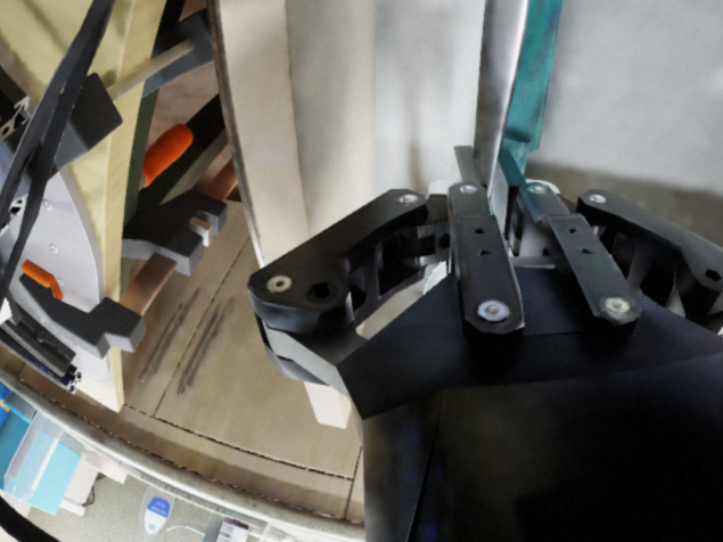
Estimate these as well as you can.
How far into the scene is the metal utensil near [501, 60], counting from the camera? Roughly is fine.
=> Roughly 11 cm.
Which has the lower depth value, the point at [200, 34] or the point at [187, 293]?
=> The point at [200, 34] is the nearer one.
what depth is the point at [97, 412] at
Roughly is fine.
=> Roughly 76 cm from the viewpoint.
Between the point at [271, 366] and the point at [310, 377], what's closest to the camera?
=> Going with the point at [310, 377].
